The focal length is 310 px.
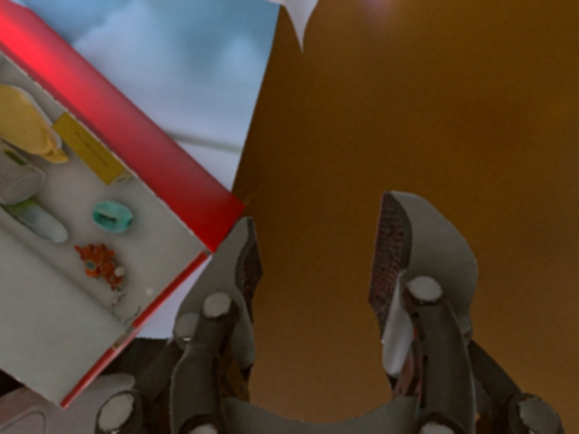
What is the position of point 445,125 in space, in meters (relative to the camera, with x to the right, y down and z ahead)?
(0.491, -0.286, 0.957)

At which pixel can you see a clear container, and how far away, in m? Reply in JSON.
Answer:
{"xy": [4, 183], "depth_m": 0.286}

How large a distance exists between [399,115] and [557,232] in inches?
26.13

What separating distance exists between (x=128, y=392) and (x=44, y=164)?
335 mm

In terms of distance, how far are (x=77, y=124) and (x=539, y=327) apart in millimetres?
1454

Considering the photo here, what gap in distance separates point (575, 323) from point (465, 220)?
0.581m

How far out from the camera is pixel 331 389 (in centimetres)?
125.5

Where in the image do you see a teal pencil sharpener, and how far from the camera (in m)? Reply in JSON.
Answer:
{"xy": [107, 220], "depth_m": 0.318}

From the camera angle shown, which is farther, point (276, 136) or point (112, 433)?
point (276, 136)

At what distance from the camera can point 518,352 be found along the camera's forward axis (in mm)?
1137

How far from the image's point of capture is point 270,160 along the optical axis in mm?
1037

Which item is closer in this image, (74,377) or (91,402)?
(74,377)

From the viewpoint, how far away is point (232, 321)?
0.082 m

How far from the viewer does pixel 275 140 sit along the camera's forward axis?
3.340ft

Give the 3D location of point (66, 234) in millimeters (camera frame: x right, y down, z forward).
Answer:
(-230, 18, 331)

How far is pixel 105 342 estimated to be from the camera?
331 mm

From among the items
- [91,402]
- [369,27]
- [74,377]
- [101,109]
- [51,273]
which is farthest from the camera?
[369,27]

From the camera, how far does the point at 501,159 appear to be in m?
0.967

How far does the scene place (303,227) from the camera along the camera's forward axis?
1087mm
